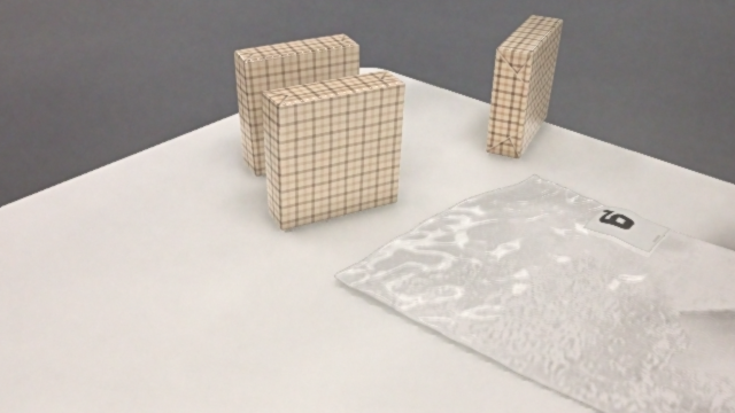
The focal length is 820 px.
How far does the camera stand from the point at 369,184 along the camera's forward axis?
63.5 centimetres

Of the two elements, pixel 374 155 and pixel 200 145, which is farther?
pixel 200 145

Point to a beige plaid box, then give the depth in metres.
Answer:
[507,127], 0.713 metres

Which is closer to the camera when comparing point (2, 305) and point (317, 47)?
point (2, 305)

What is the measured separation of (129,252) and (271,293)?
0.389ft

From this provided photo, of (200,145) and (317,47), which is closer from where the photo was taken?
(317,47)

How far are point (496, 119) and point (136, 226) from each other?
31.6 centimetres

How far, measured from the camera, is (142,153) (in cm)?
73.2

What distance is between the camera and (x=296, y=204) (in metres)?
0.614

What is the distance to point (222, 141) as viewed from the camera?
2.470 feet

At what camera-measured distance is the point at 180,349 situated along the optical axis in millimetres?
505

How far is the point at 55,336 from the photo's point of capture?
0.514m

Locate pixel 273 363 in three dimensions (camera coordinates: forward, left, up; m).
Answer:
(0.495, 0.057, -0.095)

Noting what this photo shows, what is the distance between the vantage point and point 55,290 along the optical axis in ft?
1.823

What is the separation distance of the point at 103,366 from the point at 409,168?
321 mm

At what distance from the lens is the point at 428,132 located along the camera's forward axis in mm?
773

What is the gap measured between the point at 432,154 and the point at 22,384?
39.5cm

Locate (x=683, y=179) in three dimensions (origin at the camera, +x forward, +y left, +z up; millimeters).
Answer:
(697, -270, 23)
